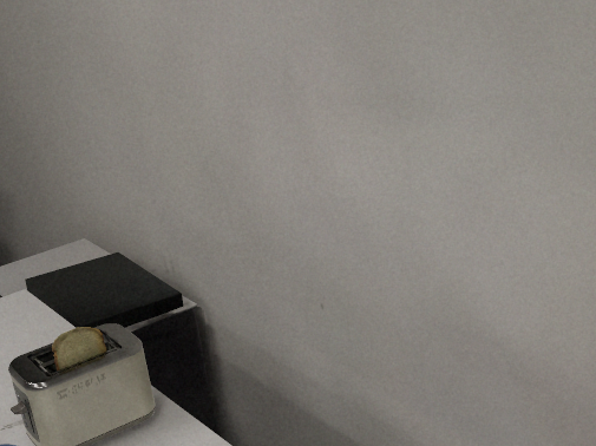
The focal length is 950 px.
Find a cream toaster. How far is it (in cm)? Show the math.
Location: (51, 411)
Endpoints: (21, 415), (145, 360)
Apparent size = sqrt((145 - 21)**2 + (415 - 360)**2) = 136 px
True size ~ 26.3 cm
Distance = focal length * true size / apparent size = 950 * 26.3 / 136 = 183.7 cm
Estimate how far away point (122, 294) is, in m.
2.828
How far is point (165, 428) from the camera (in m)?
1.965
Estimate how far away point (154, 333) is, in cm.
276.4
